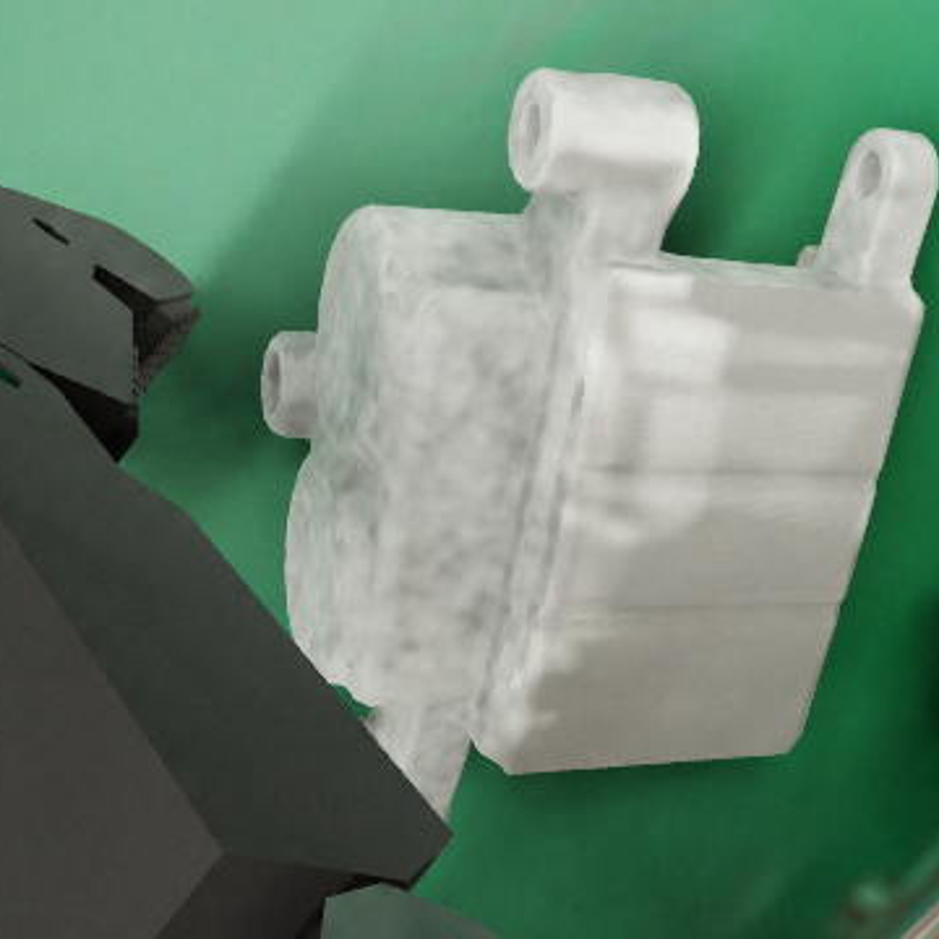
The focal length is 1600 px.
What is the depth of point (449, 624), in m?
0.191
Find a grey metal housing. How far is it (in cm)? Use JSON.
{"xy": [562, 517], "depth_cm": 18.2}
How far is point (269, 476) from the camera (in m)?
0.229
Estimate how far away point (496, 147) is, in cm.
21.0
